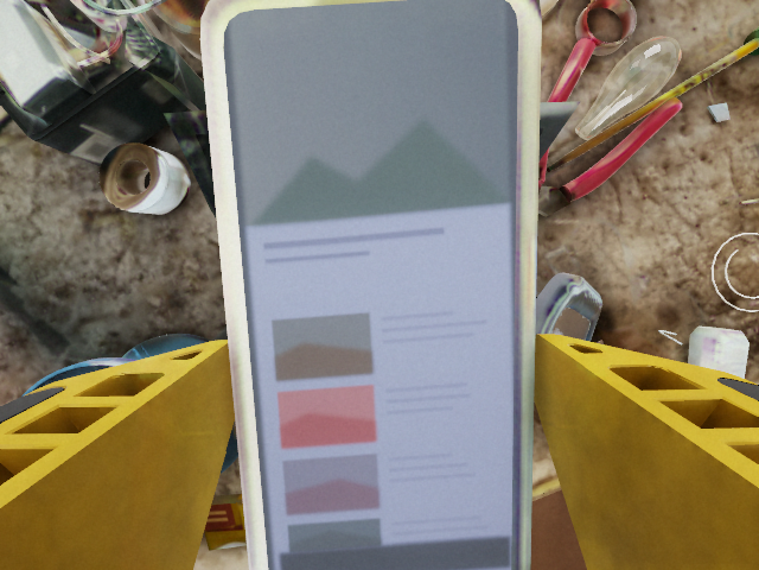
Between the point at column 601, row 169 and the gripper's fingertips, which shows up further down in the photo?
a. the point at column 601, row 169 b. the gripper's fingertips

b. the gripper's fingertips

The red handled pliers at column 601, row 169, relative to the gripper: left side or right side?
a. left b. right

b. right

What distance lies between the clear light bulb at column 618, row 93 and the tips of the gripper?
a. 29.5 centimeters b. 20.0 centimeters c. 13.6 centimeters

a. 29.5 centimeters

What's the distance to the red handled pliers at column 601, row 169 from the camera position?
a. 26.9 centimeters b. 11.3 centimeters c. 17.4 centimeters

a. 26.9 centimeters

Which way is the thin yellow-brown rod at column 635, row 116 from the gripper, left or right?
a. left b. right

b. right

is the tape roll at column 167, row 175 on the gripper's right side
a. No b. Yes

a. No

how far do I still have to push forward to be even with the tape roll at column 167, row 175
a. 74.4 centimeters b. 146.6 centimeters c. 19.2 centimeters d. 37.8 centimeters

c. 19.2 centimeters

